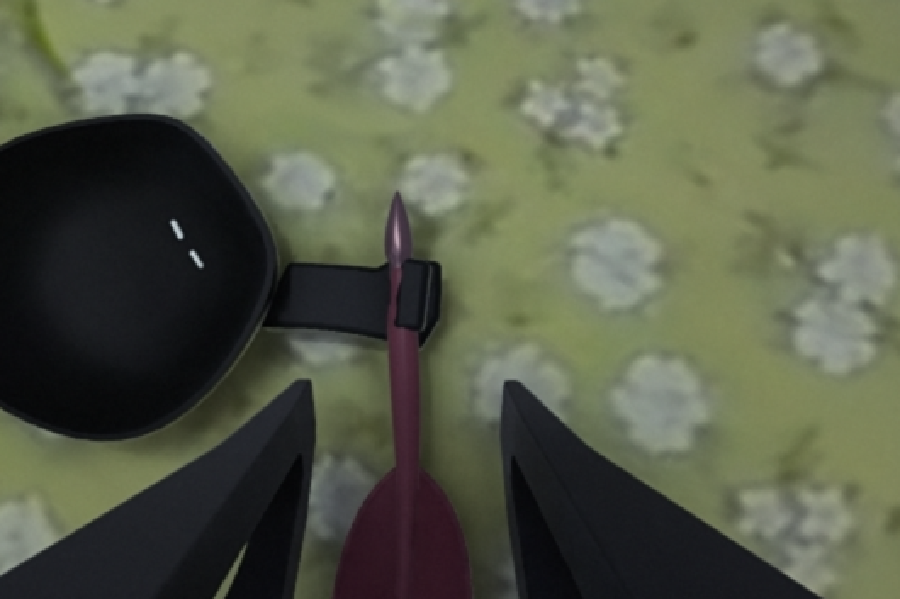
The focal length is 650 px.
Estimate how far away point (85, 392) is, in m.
0.143
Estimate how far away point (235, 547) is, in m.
0.080
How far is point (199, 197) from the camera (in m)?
0.155
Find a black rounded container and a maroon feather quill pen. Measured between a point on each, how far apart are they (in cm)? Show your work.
Black rounded container: pixel (60, 262), depth ≈ 15.3 cm
Maroon feather quill pen: pixel (425, 582), depth ≈ 13.6 cm
Gap in the image plane ≈ 11.0 cm
Depth gap = 15.3 - 13.6 = 1.7 cm
Distance = √(gap in the image plane² + depth gap²) = √(11.0² + 1.7²) = 11.1 cm
